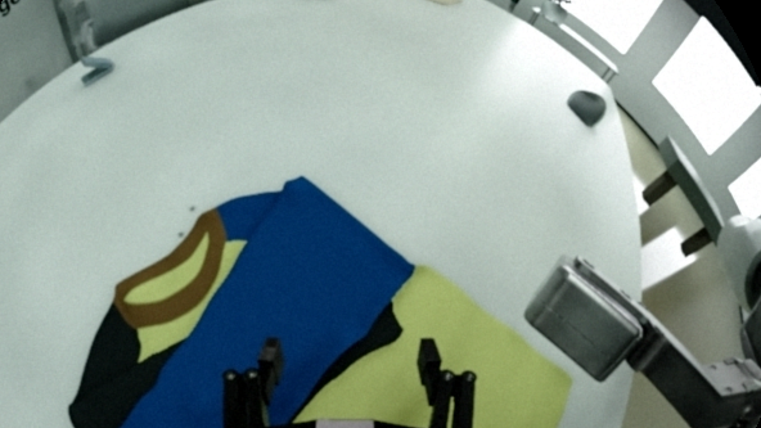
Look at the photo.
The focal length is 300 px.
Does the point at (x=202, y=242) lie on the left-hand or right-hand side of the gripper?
Left for the point at (x=202, y=242).
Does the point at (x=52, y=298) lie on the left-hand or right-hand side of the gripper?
Left for the point at (x=52, y=298).
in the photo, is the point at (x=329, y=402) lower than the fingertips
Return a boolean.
True.
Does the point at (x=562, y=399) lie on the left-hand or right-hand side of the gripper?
Right for the point at (x=562, y=399).
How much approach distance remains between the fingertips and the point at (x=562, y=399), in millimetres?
Estimated 53 millimetres.
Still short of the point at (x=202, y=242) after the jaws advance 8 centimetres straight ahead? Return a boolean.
True
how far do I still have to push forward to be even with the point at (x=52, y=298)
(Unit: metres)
Approximately 0.042 metres.
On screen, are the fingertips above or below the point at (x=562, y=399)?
The fingertips appear above the point at (x=562, y=399) in the image.
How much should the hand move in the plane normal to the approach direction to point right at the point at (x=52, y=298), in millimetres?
You'd move 314 millimetres left and 17 millimetres down.
